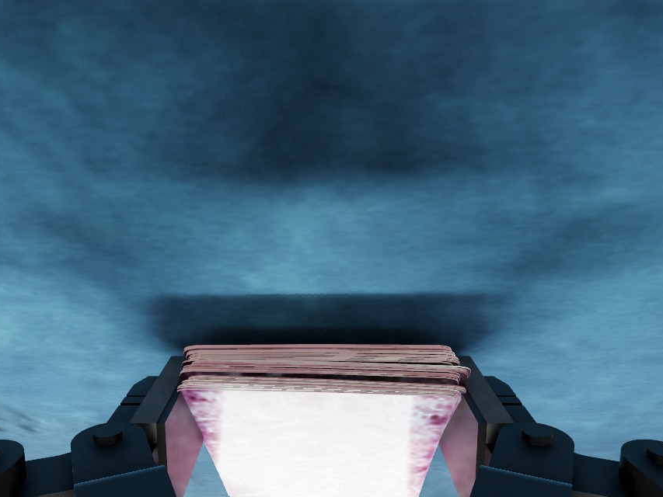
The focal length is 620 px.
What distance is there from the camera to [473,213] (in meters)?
0.10

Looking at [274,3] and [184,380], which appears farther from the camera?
[184,380]

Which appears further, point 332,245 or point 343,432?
point 343,432

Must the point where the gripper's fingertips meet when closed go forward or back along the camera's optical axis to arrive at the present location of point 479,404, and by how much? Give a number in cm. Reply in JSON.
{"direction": "back", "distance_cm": 2.8}

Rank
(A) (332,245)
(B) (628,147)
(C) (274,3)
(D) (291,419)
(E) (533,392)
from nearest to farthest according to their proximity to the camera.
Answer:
(C) (274,3) < (B) (628,147) < (A) (332,245) < (D) (291,419) < (E) (533,392)

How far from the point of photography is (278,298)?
129mm

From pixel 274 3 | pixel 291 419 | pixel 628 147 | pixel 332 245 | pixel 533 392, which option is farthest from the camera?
pixel 533 392

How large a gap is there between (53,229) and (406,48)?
69mm

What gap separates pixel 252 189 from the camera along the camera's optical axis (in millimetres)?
99

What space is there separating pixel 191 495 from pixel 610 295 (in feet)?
0.71

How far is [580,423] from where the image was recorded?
0.20 metres

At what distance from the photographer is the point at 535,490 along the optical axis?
82mm

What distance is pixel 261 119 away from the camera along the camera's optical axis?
0.09 meters

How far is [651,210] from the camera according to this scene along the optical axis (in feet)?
0.34

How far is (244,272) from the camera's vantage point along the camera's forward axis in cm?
12.0

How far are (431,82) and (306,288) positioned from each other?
0.06 meters

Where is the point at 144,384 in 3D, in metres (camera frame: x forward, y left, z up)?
(0.138, 0.042, -0.031)

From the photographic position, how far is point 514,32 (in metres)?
0.07

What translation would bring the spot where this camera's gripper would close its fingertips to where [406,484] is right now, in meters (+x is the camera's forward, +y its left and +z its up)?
(0.030, -0.024, -0.032)

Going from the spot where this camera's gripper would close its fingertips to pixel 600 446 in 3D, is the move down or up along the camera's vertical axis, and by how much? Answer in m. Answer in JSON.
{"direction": "down", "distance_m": 0.032}

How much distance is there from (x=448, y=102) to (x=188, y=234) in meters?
0.05

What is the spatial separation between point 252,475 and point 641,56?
0.14m

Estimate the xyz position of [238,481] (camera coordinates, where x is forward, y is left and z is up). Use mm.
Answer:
(180, 27, -68)

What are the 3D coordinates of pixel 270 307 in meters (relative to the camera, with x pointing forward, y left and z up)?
(0.132, 0.013, -0.012)

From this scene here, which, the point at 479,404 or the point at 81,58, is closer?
the point at 81,58

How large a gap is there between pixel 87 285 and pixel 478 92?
8.5cm

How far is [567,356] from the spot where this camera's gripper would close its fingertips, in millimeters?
61
